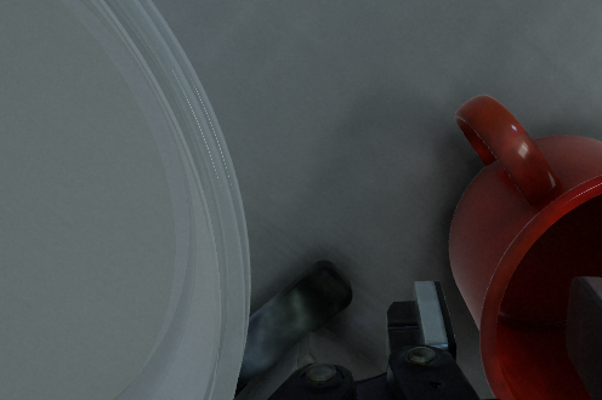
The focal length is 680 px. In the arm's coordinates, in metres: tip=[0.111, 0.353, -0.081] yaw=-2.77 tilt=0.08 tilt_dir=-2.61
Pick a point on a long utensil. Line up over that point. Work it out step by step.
Long utensil: pixel (290, 313)
Where the gripper would land: (497, 300)
Error right in the picture ≈ -0.059 m
Error up in the picture ≈ -0.031 m
Picture right, in the arm's axes = (cos(yaw), sin(yaw)) = (cos(-2.77), sin(-2.77)) = (-0.932, -0.363)
Picture up, in the arm's axes = (-sin(yaw), cos(yaw)) = (0.363, -0.932)
Move = error right * picture right + error up * picture up = -0.059 * (-0.932, -0.363) + (-0.031) * (0.363, -0.932) = (0.044, 0.050) m
Goal = tip + move = (0.111, 0.353) + (0.044, 0.050) = (0.155, 0.403) m
Distance to move = sqrt(0.044^2 + 0.050^2) = 0.067 m
Lined up before moving (within 0.02 m)? 0.067 >= 0.02, so no
